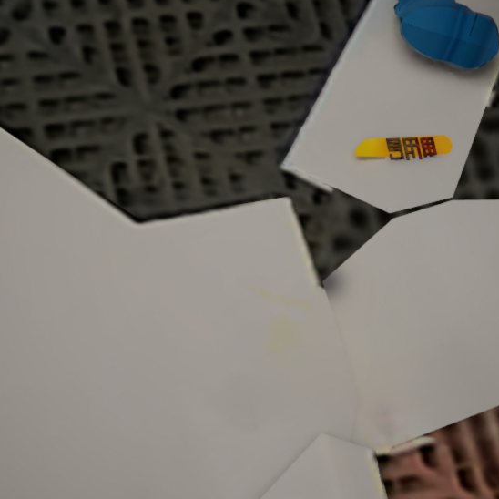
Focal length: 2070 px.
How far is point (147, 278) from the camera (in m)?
2.147
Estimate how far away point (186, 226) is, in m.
2.187
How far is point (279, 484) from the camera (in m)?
2.043
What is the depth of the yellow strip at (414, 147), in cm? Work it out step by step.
Real size: about 11.1 cm
Edge pixels: (356, 151), (452, 146)
Size in pixels = sqrt((452 - 356)^2 + (151 - 146)^2) = 96 px
Distance = focal length * real size / size in pixels = 2070 * 11.1 / 96 = 239.3 cm
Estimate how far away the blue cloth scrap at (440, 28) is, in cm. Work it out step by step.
Real size: about 7.0 cm
Edge pixels: (423, 55), (458, 3)
Size in pixels = sqrt((458 - 423)^2 + (55 - 3)^2) = 63 px
Distance = focal length * real size / size in pixels = 2070 * 7.0 / 63 = 230.0 cm
